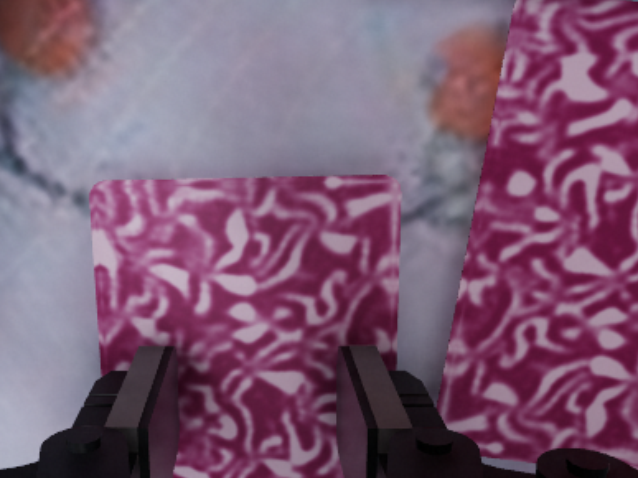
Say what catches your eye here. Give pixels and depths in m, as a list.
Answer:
- playing card [602, 228]: 0.156 m

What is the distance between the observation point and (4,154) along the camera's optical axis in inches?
5.78

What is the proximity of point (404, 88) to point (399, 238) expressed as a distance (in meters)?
0.027

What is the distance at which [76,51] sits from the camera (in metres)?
0.144

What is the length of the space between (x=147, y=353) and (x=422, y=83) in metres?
0.069

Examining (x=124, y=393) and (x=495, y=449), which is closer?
(x=124, y=393)

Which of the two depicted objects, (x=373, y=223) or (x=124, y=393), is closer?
(x=124, y=393)

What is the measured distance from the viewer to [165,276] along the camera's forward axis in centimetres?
15.2

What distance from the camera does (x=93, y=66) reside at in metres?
0.144

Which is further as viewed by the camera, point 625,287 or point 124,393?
point 625,287

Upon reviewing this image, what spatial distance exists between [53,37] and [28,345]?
0.060 meters

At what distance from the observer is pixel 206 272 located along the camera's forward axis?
0.152 meters

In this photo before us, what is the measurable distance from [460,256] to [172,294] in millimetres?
55

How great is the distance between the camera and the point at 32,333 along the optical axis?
155 mm

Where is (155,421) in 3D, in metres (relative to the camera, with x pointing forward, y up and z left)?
(0.127, -0.029, 0.026)

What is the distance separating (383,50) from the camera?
148 mm

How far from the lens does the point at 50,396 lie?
159 mm

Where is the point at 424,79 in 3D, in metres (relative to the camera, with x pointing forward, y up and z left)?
(0.149, 0.028, -0.018)
